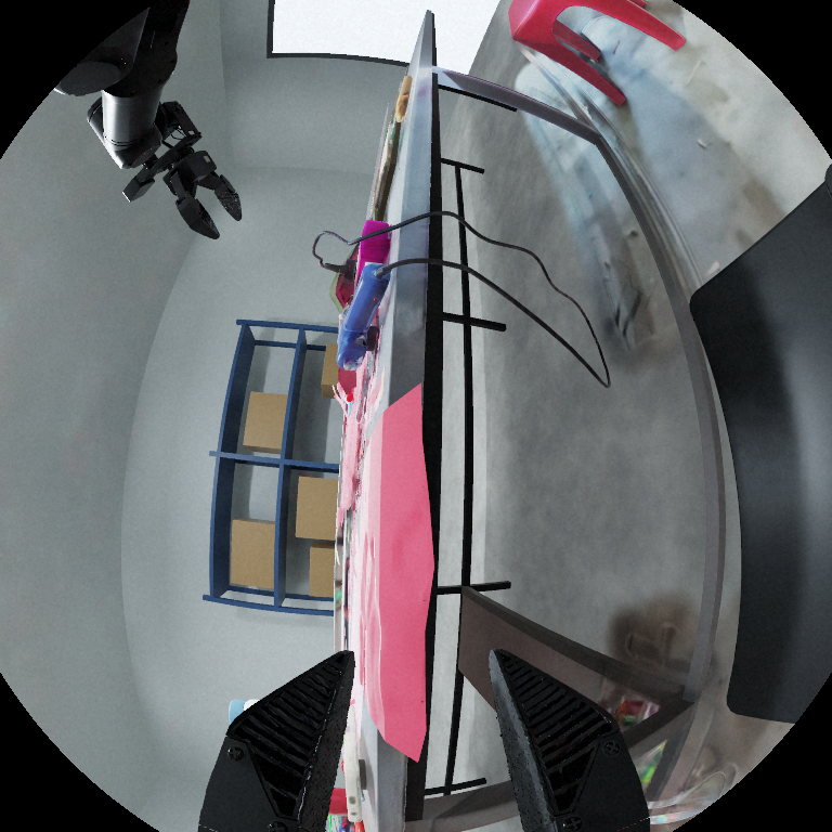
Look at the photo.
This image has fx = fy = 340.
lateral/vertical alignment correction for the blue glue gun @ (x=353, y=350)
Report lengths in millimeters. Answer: 62 mm to the left and 98 mm up should do it.
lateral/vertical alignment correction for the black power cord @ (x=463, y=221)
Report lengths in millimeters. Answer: 41 mm to the right and 221 mm up should do it.
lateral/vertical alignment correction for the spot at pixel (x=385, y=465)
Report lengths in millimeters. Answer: 20 mm to the left and 37 mm up should do it.
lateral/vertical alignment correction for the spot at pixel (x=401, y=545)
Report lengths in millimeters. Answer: 10 mm to the left and 6 mm up should do it.
